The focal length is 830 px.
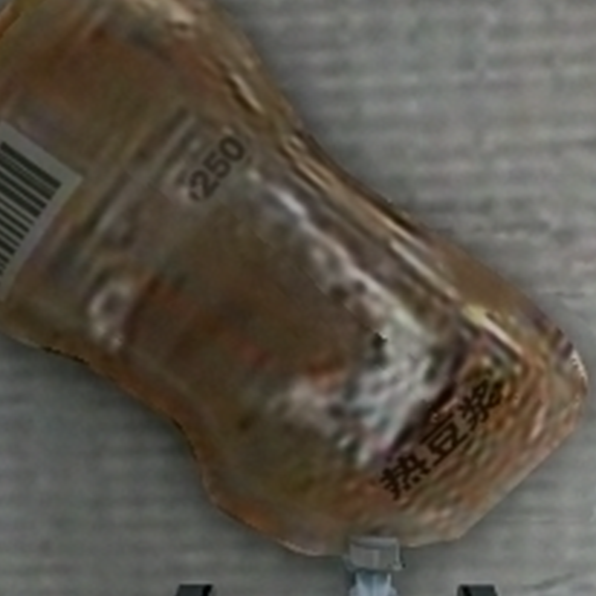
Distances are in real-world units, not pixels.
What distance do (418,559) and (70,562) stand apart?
0.353ft

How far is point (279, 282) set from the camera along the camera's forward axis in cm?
20.5

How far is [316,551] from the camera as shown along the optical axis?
0.794 ft

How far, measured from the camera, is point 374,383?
0.684ft

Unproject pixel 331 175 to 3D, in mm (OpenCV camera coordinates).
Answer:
(9, -32, 224)

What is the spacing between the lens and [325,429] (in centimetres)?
21.5

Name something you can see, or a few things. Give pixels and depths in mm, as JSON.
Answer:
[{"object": "brown pouch", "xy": [238, 290], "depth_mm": 206}]

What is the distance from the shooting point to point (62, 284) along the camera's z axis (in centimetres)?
21.8

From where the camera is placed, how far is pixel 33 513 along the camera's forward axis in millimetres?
255

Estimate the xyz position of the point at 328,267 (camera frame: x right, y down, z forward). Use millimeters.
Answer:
(8, -7, 206)

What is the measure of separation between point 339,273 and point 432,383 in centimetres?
3.7

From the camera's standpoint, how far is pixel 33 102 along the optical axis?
208 millimetres

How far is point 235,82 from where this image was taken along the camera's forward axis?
0.218 meters
